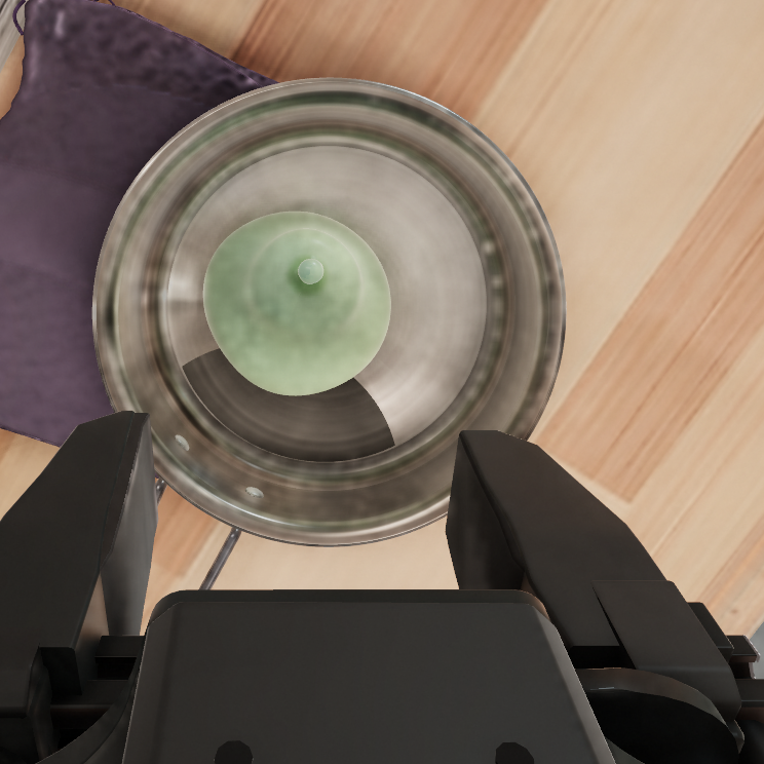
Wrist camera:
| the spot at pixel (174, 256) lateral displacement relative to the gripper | Left 1.1 inches |
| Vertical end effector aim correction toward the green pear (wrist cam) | Up |
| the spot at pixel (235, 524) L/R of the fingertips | Left |
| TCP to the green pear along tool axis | 1.1 inches |
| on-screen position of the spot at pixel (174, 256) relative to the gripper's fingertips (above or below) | Above |
